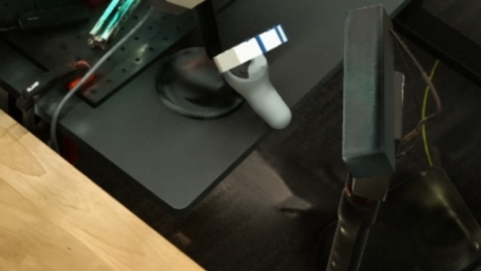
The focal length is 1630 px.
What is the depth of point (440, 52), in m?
3.050
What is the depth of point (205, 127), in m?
1.988
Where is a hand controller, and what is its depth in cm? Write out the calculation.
Location: (245, 74)
Opposite edges: (246, 39), (288, 123)
Span in the image = sqrt((288 - 246)^2 + (123 - 39)^2) = 94 px
Real span: about 11.8 cm
Distance = focal length * real span / span in the image = 1630 * 11.8 / 94 = 204.6 cm
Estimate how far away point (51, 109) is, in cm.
196.7
